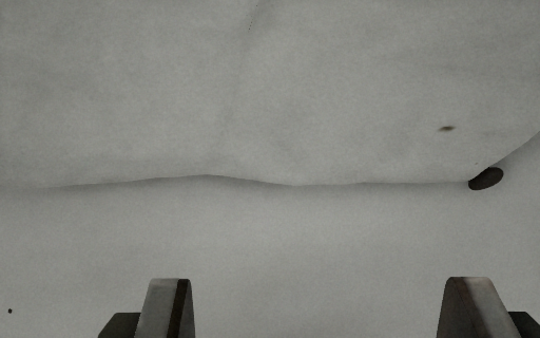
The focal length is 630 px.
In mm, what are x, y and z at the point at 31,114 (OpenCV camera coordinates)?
(-52, -12, 138)

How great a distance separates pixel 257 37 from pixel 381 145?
4.8cm

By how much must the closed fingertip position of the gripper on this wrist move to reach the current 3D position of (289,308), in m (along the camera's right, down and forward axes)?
(-0.002, 0.024, 0.113)

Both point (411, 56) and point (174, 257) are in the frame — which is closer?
point (411, 56)

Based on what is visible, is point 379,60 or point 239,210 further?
point 239,210

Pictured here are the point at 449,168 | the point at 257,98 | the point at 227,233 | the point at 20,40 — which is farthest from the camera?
the point at 227,233

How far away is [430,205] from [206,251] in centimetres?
7.6

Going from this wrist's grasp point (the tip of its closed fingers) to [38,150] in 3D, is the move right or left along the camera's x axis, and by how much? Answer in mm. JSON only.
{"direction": "left", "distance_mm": 60}

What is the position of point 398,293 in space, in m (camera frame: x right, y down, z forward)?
(0.045, 0.044, 0.225)

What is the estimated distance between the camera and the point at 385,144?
17.6 cm

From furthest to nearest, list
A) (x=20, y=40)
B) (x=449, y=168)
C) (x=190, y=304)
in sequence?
1. (x=449, y=168)
2. (x=20, y=40)
3. (x=190, y=304)

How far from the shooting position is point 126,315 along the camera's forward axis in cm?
10.1

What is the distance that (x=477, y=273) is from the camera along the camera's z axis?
0.726ft

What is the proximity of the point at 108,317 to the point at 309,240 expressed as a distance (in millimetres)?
78

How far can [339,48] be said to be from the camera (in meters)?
0.151

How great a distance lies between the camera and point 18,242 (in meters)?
0.210

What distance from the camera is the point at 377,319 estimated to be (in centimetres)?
23.0

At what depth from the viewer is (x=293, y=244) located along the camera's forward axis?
0.214 metres

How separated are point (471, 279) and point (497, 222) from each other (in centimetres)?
11.6

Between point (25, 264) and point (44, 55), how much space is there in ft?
0.335

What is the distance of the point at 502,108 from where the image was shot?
0.168 meters

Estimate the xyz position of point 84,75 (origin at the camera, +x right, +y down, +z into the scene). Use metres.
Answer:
(-0.042, -0.021, 0.143)

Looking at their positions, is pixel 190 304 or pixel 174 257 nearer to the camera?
pixel 190 304

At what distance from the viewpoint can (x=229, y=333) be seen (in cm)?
23.2

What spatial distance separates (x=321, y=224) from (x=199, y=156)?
0.061 metres

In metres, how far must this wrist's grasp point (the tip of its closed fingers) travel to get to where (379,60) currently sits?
0.067

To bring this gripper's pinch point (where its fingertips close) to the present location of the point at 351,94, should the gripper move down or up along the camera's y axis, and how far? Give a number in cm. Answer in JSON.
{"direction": "up", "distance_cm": 4.4}
